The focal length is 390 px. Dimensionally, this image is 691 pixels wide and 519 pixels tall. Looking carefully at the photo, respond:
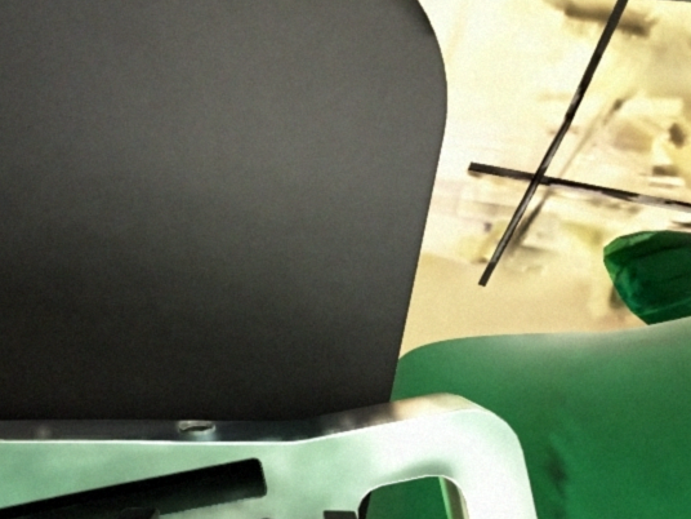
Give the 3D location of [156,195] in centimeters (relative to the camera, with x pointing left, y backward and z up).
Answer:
(6.1, -12.0, 1.9)

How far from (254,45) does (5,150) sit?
8.5 cm

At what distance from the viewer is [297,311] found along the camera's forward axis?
0.122 metres

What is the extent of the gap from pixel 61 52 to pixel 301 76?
76 mm

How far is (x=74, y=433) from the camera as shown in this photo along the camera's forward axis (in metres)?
0.093

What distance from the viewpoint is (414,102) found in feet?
0.449

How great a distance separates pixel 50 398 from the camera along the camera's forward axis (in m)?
0.106

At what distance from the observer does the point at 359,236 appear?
129 mm

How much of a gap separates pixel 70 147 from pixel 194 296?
0.061 meters

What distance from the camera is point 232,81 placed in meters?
0.129

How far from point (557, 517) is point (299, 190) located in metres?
0.366

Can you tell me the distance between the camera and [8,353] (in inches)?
4.15

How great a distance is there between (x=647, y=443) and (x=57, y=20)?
1.591 ft

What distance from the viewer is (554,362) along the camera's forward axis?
612mm

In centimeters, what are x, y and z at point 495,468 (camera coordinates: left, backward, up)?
(-3.8, -10.5, -5.7)

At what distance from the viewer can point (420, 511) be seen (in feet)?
1.340

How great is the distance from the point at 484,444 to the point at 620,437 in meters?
0.373

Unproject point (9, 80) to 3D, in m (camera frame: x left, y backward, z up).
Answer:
(0.107, -0.117, 0.055)
